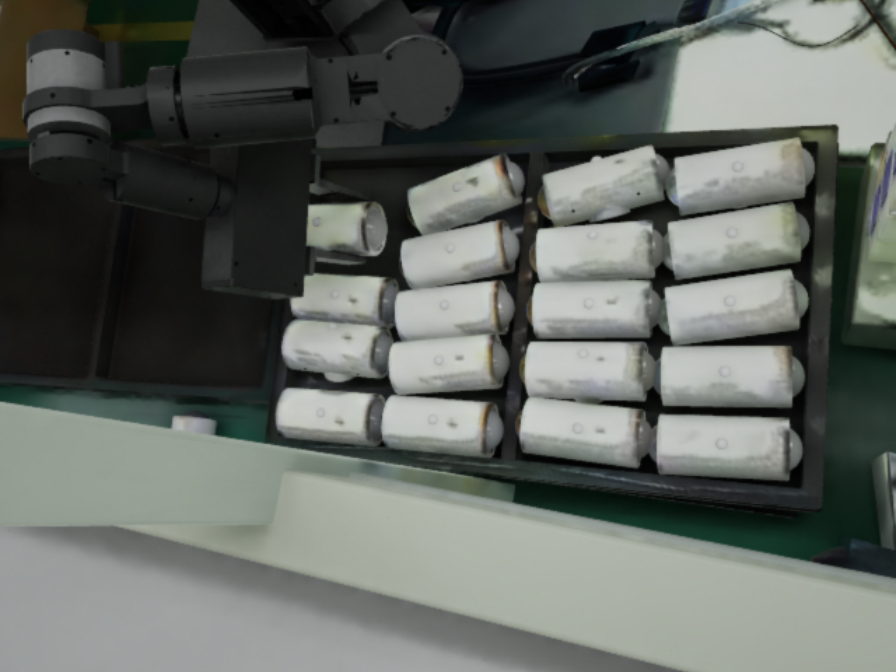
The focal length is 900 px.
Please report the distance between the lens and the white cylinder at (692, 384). 77.0 centimetres
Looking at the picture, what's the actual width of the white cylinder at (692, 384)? 5.2 centimetres
